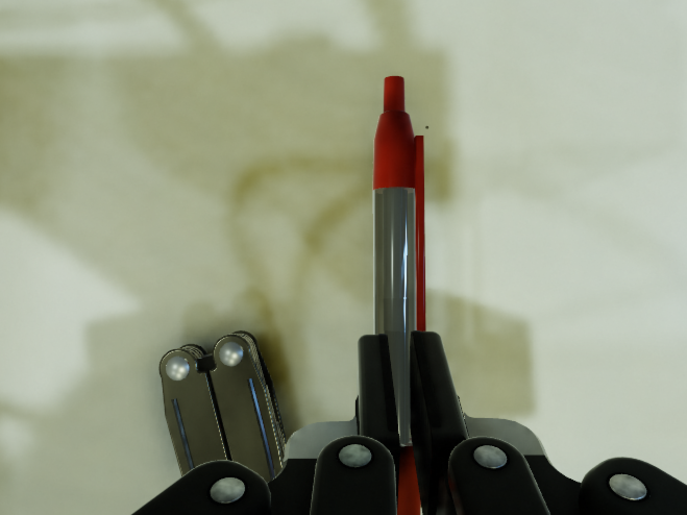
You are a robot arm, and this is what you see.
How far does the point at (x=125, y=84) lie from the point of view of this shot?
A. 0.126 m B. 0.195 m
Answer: B. 0.195 m
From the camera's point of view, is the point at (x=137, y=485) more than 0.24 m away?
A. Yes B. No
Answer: B. No
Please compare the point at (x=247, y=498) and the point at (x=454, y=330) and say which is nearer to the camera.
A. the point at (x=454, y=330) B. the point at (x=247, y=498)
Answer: B. the point at (x=247, y=498)
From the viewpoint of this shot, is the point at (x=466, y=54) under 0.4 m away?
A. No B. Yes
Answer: B. Yes
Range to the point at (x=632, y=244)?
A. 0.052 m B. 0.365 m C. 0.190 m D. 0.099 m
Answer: C. 0.190 m
